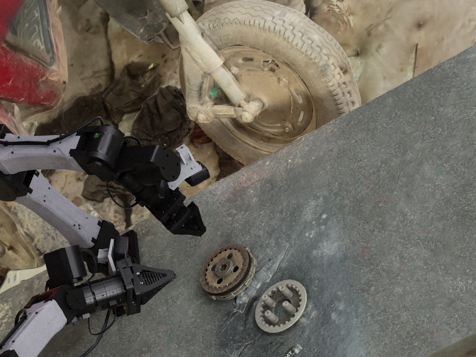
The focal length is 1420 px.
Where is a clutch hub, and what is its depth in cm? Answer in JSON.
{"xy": [235, 260], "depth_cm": 272.6}
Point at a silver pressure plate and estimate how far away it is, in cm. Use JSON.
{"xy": [282, 288], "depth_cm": 261.2}
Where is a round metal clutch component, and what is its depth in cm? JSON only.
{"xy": [236, 281], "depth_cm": 269.2}
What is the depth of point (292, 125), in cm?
310.4
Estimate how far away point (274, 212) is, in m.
2.785
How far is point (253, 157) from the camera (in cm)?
319.9
